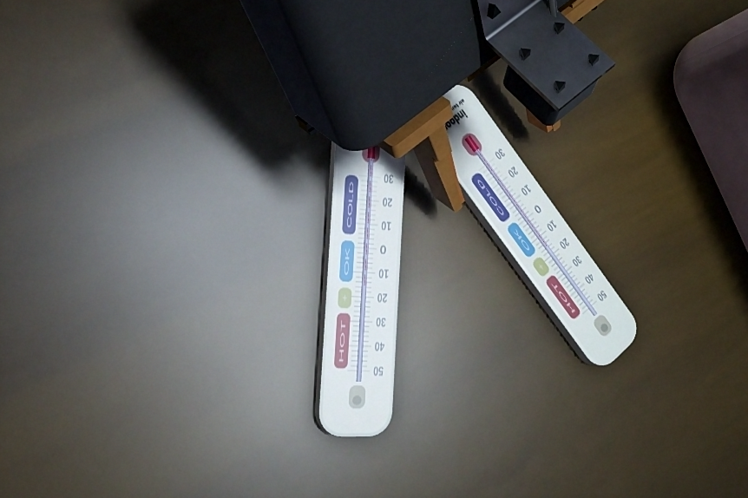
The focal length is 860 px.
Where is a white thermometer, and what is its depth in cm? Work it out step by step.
Location: (544, 266)
Edge pixels: (499, 248), (555, 208)
Apparent size = sqrt((555 - 499)**2 + (248 - 208)**2) = 69 px
Real size ~ 3.1 cm
Depth = focal length * real size / apparent size = 860 * 3.1 / 69 = 38.6 cm
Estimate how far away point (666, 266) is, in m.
0.412
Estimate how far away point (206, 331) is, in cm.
33.7
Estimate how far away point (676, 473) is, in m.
0.403
